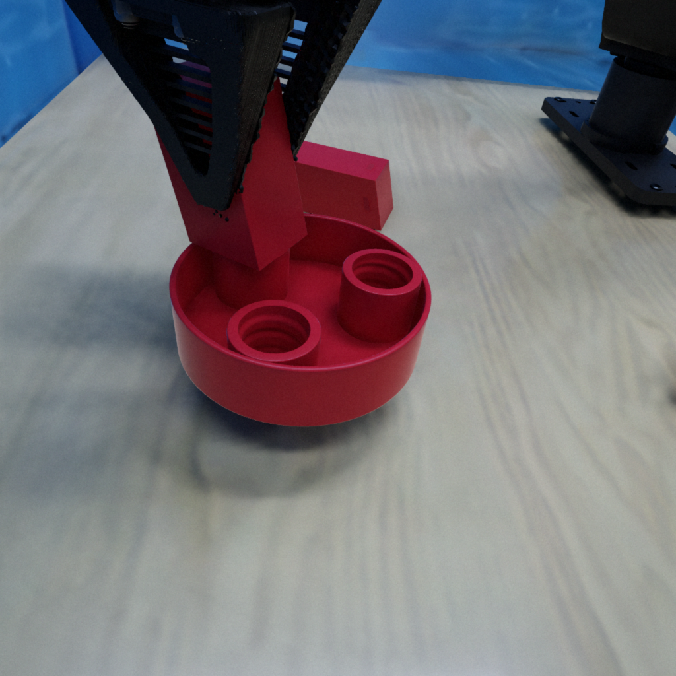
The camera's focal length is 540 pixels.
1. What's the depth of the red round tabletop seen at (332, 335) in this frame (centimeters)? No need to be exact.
23 cm
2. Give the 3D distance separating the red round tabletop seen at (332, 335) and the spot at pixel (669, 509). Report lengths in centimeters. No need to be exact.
15 cm
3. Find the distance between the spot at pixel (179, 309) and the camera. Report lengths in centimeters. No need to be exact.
19 cm
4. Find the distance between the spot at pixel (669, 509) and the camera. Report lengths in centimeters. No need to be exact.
22 cm
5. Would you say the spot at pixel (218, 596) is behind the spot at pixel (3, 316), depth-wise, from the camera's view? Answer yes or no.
no
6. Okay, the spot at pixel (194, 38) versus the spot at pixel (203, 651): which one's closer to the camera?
the spot at pixel (194, 38)
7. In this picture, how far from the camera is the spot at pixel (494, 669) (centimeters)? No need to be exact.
17 cm
